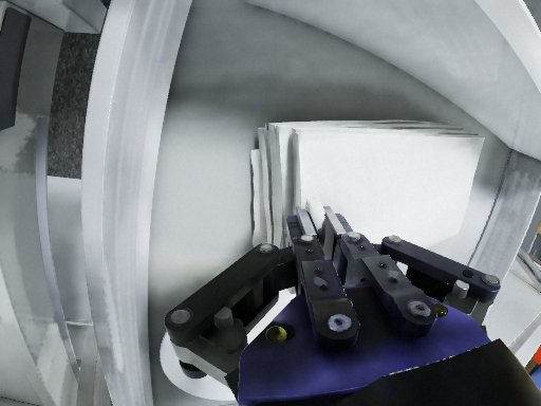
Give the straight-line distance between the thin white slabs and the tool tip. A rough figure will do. ~5 cm
